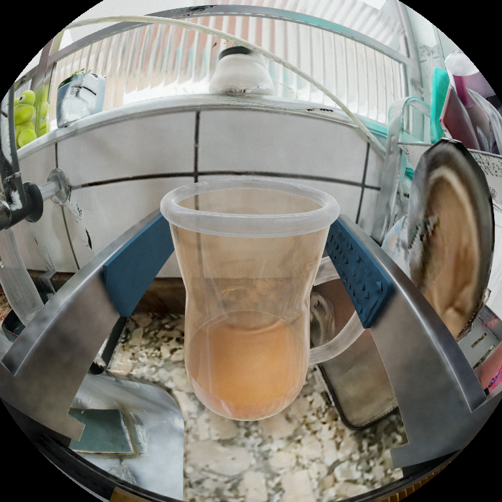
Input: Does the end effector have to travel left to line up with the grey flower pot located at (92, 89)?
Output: yes
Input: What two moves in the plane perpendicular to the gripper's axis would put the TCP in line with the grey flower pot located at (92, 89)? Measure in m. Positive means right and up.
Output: [-0.202, 0.145]
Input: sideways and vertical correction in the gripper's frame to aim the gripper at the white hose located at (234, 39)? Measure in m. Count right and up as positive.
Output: [-0.016, 0.134]
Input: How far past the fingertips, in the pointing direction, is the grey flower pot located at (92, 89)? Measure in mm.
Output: 118
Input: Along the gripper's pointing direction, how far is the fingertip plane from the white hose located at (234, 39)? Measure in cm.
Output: 7.5
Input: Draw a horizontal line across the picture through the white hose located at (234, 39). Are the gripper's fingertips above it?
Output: no
